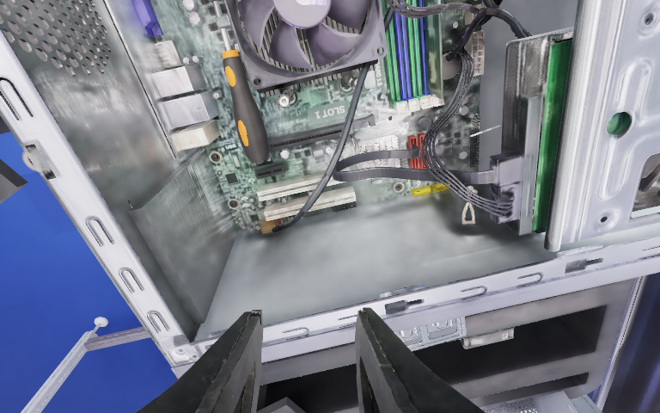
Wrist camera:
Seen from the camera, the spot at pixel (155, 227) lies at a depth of 0.16 m.
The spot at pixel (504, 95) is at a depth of 0.15 m.
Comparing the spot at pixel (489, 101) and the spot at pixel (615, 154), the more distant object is the spot at pixel (489, 101).
